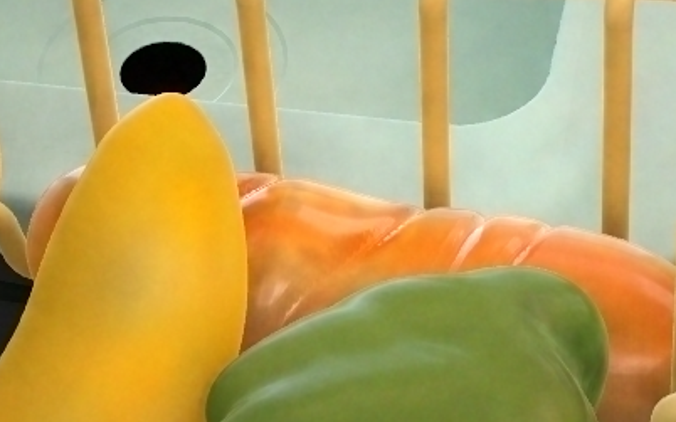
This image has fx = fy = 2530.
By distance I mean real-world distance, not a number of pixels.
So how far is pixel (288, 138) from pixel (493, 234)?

2.7 in.

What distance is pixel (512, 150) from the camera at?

16.1 in.

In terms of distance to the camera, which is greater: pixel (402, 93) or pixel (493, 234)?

Pixel (402, 93).

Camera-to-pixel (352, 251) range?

13.9 in.

